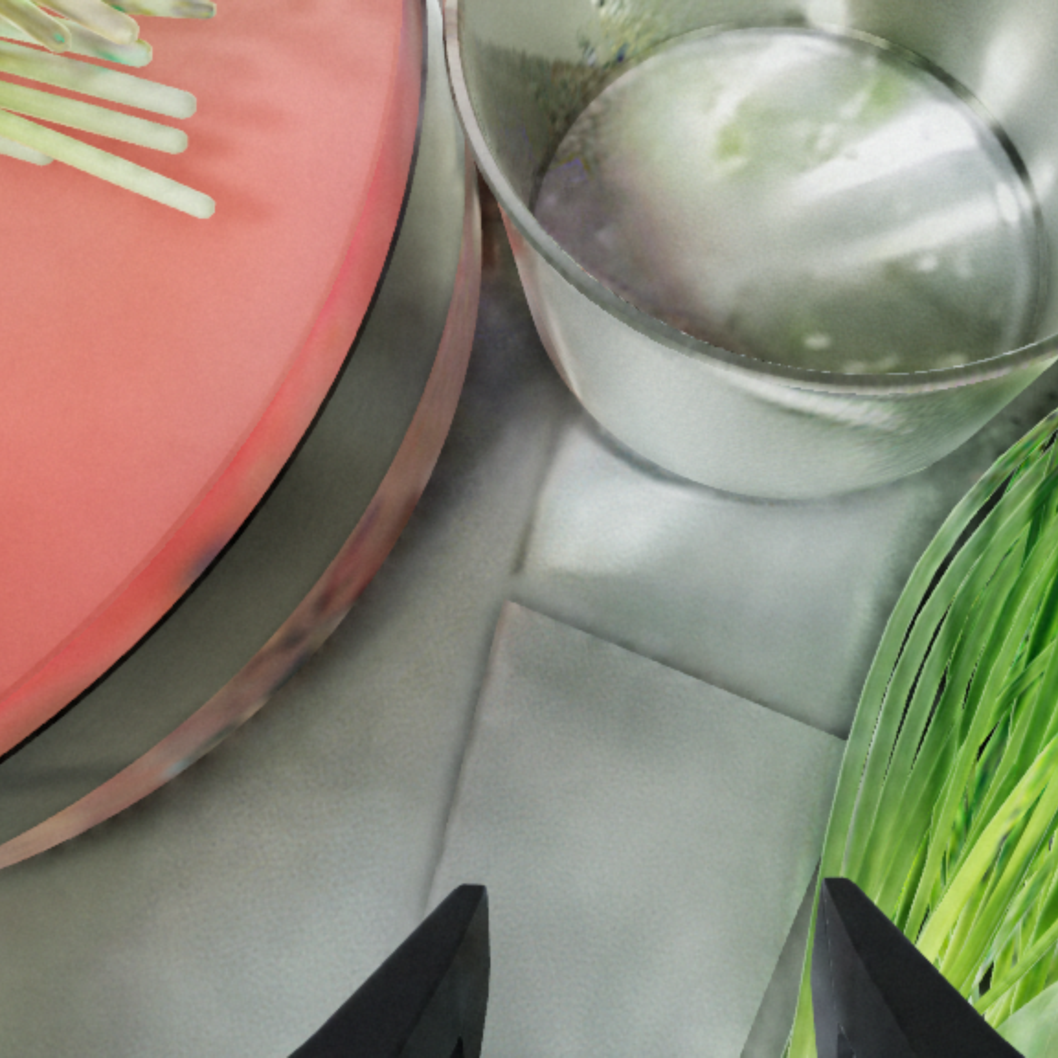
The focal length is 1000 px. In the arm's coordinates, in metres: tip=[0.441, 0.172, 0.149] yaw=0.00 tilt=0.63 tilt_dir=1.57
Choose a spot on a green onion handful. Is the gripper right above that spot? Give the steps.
Green onion handful: at (41, 100)
Where the gripper would land: (645, 824)
Gap right in the image ≈ -0.133 m
Gap up in the image ≈ 0.149 m
Image right, in the arm's axes = (cos(yaw), sin(yaw)) = (cos(0.00), sin(0.00)) = (1.000, 0.000)
Image up, in the arm's axes = (-sin(yaw), cos(yaw)) = (0.000, 1.000)
Move = gap right × image right + gap up × image up = -0.133 × (1.000, 0.000) + 0.149 × (0.000, 1.000) = (-0.133, 0.149) m
Target = tip + move = (0.441, 0.172) + (-0.133, 0.149) = (0.308, 0.321) m
Length of the move = √((-0.133)² + 0.149²) = 0.200 m
Lined up (within 0.02 m)? 0.200 ≥ 0.02, so no
